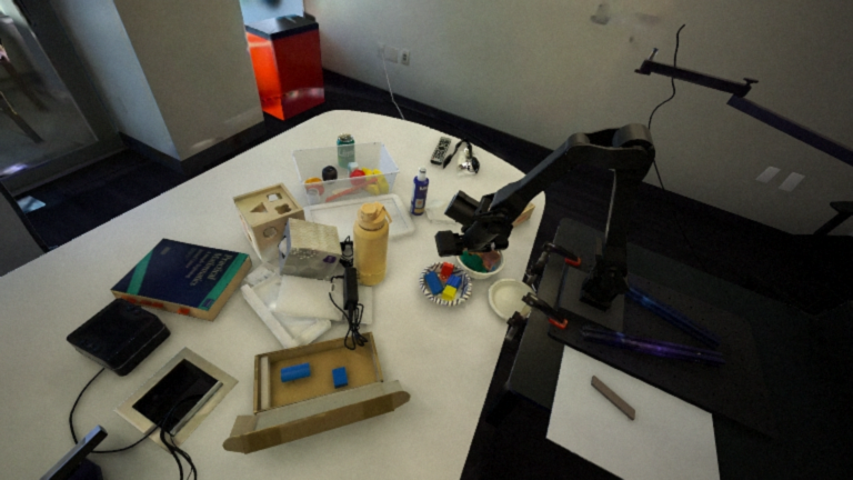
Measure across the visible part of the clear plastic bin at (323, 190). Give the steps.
Real size ≈ 35.4 cm
Edges: (298, 178), (396, 164)
Size in pixels = √((396 − 298)² + (178 − 164)²) = 99 px
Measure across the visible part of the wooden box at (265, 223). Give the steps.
Real size ≈ 18.5 cm
Edges: (244, 231), (304, 210)
Size in pixels = √((304 − 244)² + (231 − 210)²) = 64 px
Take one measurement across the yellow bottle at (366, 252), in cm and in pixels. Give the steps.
Real size ≈ 8.9 cm
Edges: (353, 252), (387, 252)
Size in pixels = 387 − 353 = 34 px
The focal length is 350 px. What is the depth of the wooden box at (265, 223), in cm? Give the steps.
Depth = focal length × real size / size in pixels = 350 × 18.5 / 64 = 101.2 cm
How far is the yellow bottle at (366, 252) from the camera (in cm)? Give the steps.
Depth = focal length × real size / size in pixels = 350 × 8.9 / 34 = 91.6 cm
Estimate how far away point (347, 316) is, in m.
0.845
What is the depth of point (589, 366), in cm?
73.0
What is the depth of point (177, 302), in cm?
81.9
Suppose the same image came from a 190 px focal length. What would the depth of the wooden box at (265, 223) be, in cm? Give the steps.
Depth = focal length × real size / size in pixels = 190 × 18.5 / 64 = 54.9 cm
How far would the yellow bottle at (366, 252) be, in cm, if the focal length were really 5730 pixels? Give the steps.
Depth = focal length × real size / size in pixels = 5730 × 8.9 / 34 = 1499.9 cm
